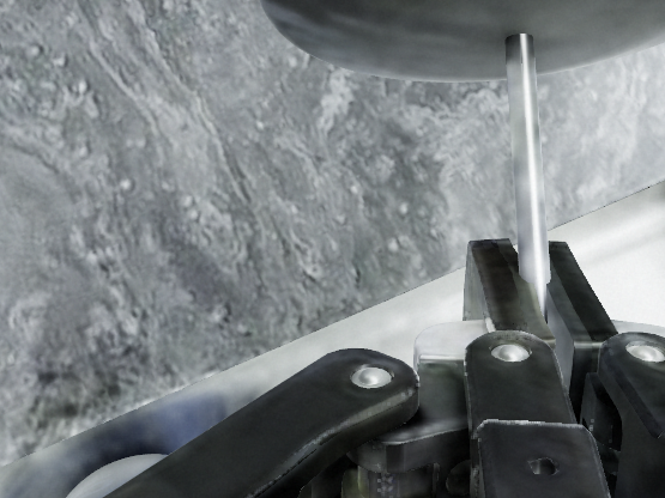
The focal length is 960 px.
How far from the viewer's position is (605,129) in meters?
0.28

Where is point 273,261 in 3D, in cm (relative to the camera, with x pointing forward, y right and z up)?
(27.8, -1.7, -0.3)

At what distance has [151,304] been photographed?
0.28m

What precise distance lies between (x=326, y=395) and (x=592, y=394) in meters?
0.04

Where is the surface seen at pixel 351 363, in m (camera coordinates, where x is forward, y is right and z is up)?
(0.122, 0.002, -0.014)

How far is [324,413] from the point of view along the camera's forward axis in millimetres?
112

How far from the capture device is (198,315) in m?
0.28

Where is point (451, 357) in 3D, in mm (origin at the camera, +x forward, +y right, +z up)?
(133, 16, -15)

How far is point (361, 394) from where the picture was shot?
116 mm

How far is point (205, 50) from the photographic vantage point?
0.917ft

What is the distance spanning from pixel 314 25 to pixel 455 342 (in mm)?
63

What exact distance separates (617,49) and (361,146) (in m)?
0.11

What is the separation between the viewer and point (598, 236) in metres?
0.42

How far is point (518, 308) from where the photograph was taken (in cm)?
14.3

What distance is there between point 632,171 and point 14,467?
272mm

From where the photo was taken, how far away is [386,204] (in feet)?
0.91
